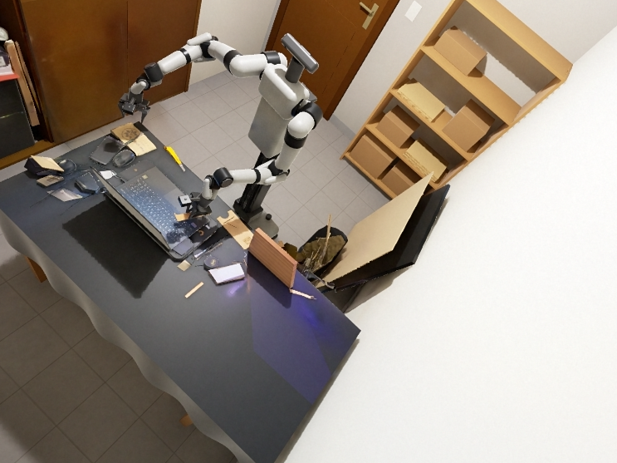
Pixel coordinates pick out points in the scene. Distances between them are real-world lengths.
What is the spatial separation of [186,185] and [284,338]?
83.9 cm

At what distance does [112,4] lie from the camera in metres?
1.975

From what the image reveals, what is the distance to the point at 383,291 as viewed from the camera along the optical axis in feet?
6.766

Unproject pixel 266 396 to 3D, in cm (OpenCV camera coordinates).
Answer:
(-16.3, 63.5, 141.7)

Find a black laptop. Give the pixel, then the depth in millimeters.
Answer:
(158, 208), 1583 millimeters

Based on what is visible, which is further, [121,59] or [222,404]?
[121,59]

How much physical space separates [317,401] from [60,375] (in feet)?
4.262

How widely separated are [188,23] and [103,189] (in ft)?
5.230

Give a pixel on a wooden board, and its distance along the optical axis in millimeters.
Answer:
(269, 255), 1594 millimeters

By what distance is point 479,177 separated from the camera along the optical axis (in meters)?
2.154

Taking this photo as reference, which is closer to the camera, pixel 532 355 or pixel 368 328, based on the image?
pixel 532 355

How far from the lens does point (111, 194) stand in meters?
1.530

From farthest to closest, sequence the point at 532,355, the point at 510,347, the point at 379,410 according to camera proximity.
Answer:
the point at 379,410, the point at 510,347, the point at 532,355

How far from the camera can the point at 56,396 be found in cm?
178.1

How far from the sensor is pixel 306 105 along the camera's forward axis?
1472mm

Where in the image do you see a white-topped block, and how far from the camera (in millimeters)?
[232, 273], 1588 millimeters

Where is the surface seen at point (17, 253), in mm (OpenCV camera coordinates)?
(-1599, 119, 2014)

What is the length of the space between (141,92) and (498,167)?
179.5cm

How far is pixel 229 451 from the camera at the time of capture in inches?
76.77

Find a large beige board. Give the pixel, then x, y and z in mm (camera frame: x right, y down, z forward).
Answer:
[391,215], at (532, -101, 2352)

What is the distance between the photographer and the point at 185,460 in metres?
1.859
